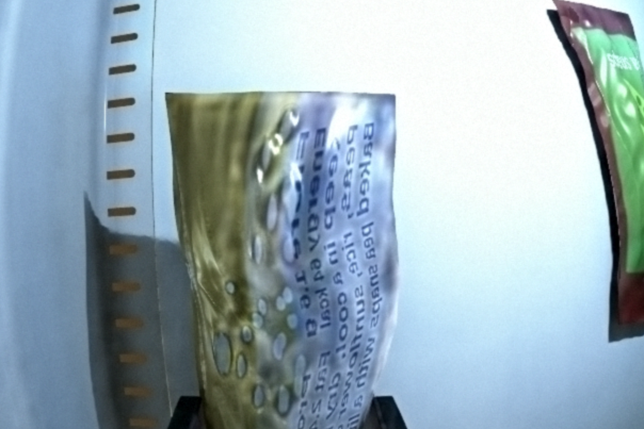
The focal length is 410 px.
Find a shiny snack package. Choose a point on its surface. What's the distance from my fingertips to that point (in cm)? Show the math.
Where the fingertips would meet: pixel (287, 418), depth ≈ 12.0 cm
Shiny snack package: pixel (270, 412), depth ≈ 9.6 cm
Forward = object depth − fingertip depth = 9.6 − 12.0 = -2.4 cm
Right of the fingertips ≈ -0.5 cm
Down from the fingertips ≈ -1.4 cm
Straight-line distance = √(forward² + right² + down²) = √((-2.4)² + (-0.5)² + (-1.4)²) = 2.8 cm
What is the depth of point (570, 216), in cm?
16.2
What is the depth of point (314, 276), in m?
0.098
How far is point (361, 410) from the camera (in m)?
0.106
